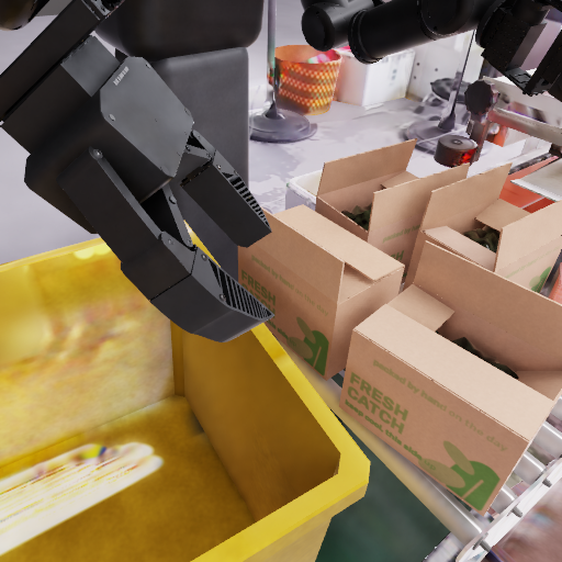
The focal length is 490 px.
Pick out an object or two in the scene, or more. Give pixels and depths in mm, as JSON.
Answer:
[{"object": "steel roller table", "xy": [541, 482], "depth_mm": 504}, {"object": "brown cardboard box", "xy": [472, 458], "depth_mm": 437}]

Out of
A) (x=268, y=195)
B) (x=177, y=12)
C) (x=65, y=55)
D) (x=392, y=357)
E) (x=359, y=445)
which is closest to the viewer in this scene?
(x=65, y=55)

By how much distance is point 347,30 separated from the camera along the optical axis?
0.829 meters

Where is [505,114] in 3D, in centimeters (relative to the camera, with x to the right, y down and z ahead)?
(39.3, -29.1, 85.0)

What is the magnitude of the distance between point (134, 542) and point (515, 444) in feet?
1.463

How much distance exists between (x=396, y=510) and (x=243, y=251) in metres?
0.388

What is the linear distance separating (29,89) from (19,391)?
0.488 meters

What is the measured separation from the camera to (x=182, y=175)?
1.005ft

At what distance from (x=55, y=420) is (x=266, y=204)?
1.485m

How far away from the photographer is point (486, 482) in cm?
43.7

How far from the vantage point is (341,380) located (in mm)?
795

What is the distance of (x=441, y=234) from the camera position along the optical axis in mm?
630

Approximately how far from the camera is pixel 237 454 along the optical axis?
0.600 meters

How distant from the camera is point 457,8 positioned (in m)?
0.630

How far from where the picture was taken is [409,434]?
485 millimetres

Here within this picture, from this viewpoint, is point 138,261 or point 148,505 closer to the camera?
point 138,261

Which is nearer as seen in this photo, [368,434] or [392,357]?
[392,357]

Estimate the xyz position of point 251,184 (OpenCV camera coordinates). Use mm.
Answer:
(-129, -427, 2160)
